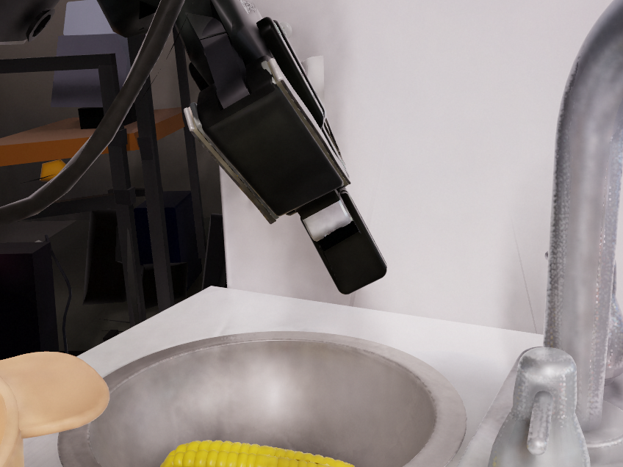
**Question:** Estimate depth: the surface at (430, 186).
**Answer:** Roughly 38.2 cm.

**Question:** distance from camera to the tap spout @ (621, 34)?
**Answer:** Around 19.3 cm.

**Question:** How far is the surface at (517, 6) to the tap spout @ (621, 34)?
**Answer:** Looks like 15.9 cm.

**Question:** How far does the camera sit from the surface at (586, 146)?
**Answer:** 21.6 cm.

